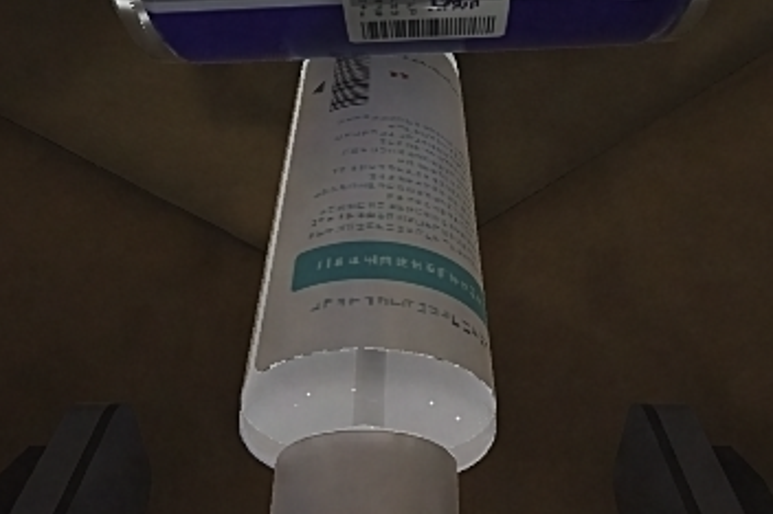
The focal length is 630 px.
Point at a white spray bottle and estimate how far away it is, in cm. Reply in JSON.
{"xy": [405, 323], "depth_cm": 8.8}
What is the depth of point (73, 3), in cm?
14.5
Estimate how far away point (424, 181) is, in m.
0.109
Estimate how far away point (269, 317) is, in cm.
9.6
